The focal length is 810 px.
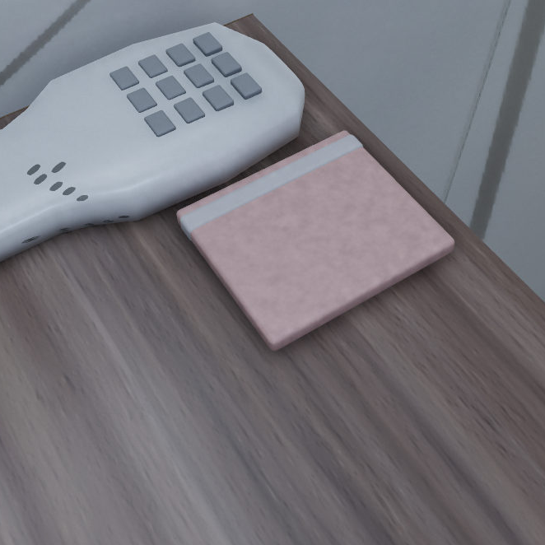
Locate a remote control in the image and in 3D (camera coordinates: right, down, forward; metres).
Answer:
[41,170], at (-0.094, -0.042, 0.328)

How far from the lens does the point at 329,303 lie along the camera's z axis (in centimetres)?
30.0

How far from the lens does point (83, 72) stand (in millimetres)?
360

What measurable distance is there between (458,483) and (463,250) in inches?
3.79

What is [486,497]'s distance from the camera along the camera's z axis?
0.264 metres

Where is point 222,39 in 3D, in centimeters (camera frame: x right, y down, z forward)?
(-2.3, -10.7, 37.0)

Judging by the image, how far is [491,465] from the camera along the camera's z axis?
27.0 cm

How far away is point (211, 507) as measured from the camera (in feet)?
0.868

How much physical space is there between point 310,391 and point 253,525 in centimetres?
5.1

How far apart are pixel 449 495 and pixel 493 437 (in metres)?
0.026

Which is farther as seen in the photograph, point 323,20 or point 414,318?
point 323,20

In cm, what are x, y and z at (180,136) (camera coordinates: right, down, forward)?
(-3.8, -5.6, 33.3)

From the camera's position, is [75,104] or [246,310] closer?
[246,310]

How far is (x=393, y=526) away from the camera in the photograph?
25.9cm

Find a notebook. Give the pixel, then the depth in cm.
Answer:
(347,234), 31.8 cm

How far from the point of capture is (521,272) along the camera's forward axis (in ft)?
3.021

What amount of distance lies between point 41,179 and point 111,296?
0.057 meters

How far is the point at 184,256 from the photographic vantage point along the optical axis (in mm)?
325

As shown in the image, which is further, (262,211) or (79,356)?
(262,211)
